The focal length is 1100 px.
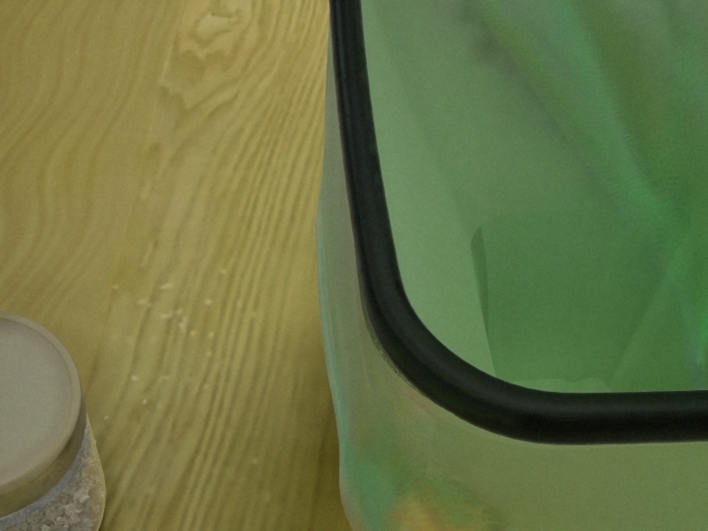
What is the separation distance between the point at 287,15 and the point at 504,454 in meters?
0.525

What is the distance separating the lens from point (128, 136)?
0.653 meters

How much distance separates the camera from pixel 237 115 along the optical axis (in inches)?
26.32

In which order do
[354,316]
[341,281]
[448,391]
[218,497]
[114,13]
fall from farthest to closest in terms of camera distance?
[114,13] → [218,497] → [341,281] → [354,316] → [448,391]

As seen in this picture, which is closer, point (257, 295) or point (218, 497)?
point (218, 497)

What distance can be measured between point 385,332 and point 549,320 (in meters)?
0.241

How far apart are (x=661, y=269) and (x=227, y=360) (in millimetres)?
224

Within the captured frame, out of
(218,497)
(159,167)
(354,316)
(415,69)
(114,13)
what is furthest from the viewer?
(114,13)

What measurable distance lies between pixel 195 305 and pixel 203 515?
12.0 centimetres

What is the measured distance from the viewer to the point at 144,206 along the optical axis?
0.620m

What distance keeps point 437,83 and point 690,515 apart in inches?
7.25

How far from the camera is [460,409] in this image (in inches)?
9.63

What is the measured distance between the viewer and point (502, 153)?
422 millimetres

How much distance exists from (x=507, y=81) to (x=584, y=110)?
3.3cm

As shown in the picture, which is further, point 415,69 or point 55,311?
point 55,311

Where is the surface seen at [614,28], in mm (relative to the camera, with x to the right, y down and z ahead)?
(96, -88, 404)

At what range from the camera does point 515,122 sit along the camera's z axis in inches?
16.42

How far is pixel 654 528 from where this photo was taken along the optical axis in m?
0.292

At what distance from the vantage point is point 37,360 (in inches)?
17.04

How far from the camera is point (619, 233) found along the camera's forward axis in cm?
44.3

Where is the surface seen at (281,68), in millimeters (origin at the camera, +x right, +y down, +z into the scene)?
(-46, -125, 696)

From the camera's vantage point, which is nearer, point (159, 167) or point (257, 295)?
point (257, 295)

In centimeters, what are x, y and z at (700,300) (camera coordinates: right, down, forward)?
(14.0, 1.4, 44.3)
